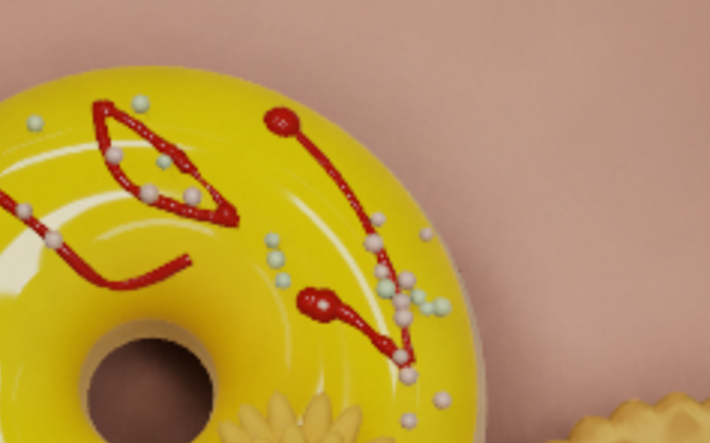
[request] Find the distance between the point at (4, 399) and the camera. (Unit: cm)
[reply] 47.7 cm
[request] what is distance of the yellow donut at (384, 387) to the camera
(Unit: cm)
[reply] 47.8 cm
[request] What's the range from the camera to the point at (468, 67)? (Unit: cm)
[reply] 51.6 cm
[request] Please compute the straight-line distance between the yellow donut at (384, 387) and the point at (37, 432). (Unit: cm)
[reply] 3.4 cm
[request] Along the viewing direction, how far away is the point at (621, 196)? (Unit: cm)
[reply] 51.4 cm
[request] Work out how far the point at (226, 7) is from the camera's viewpoint. (Unit: cm)
[reply] 51.6 cm
[request] How far does the camera sit from the point at (304, 273)? (Unit: cm)
[reply] 47.9 cm
[request] what is distance of the point at (37, 432) to the camera
(Unit: cm)
[reply] 47.8 cm
